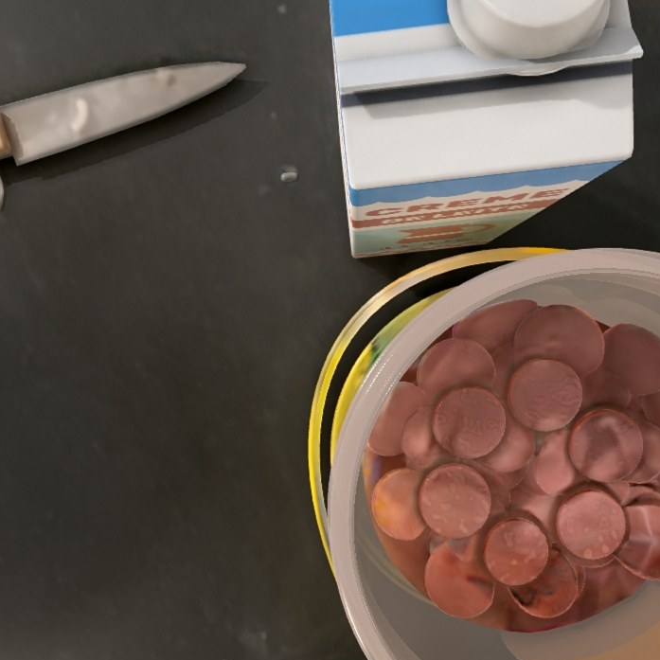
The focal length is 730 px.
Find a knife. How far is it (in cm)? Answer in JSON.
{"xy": [71, 116], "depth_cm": 39.6}
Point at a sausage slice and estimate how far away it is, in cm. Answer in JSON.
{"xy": [459, 486], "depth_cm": 34.2}
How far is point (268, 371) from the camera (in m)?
0.41
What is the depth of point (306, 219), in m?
0.41
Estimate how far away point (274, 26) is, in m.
0.41
